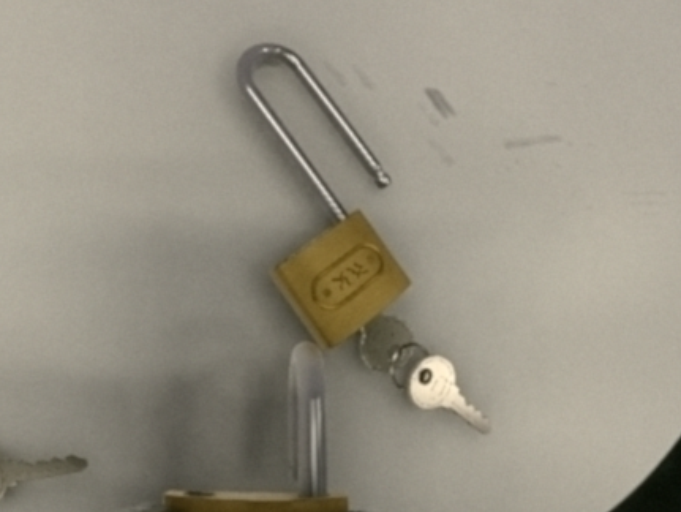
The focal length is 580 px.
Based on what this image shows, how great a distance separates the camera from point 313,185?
156mm

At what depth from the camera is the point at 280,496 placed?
0.370 ft

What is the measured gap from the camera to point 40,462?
12.5cm

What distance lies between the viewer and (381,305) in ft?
0.499
